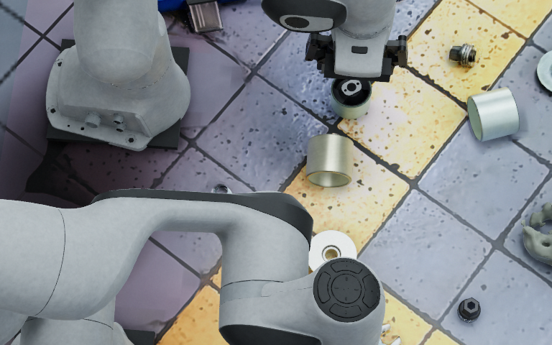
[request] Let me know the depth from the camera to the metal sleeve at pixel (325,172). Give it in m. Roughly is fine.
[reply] 2.0 metres.
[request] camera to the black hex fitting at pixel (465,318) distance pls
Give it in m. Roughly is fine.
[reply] Maybe 1.9 metres.
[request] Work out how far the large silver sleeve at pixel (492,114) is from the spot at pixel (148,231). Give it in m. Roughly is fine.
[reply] Close to 0.8 metres.
